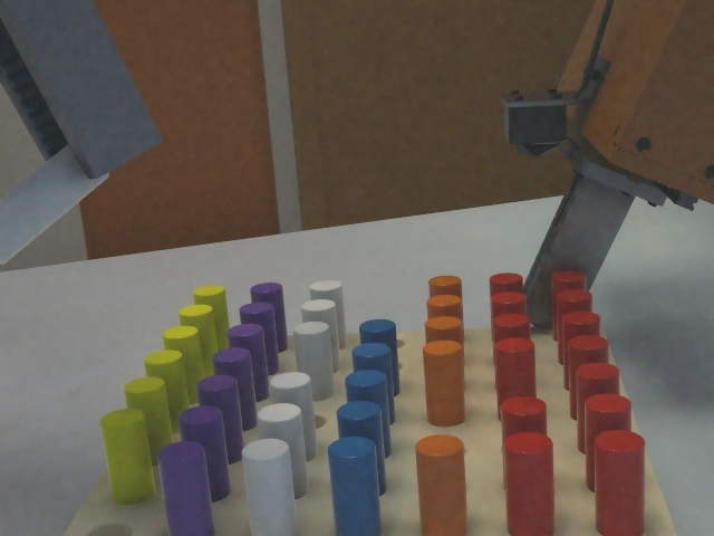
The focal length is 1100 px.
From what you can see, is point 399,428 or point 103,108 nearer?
point 103,108

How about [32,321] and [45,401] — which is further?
[32,321]

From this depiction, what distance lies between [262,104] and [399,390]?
1.267 ft

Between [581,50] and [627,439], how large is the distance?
0.814 ft

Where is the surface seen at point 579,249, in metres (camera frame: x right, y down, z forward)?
(0.096, -0.008, 0.471)

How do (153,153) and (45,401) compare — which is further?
(153,153)

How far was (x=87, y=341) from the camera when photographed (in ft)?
1.861

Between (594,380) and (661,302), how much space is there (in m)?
0.210

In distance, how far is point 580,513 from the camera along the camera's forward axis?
336mm

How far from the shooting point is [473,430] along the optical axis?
39.7 cm

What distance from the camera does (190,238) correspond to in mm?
783

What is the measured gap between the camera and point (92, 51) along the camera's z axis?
11.87 inches

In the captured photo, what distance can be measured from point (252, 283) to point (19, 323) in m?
0.132

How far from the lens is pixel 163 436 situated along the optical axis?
0.388 m

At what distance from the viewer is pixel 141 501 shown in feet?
1.195

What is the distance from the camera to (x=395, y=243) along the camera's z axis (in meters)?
0.699

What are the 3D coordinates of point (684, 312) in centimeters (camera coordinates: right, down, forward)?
(16.2, 2.2, 54.1)
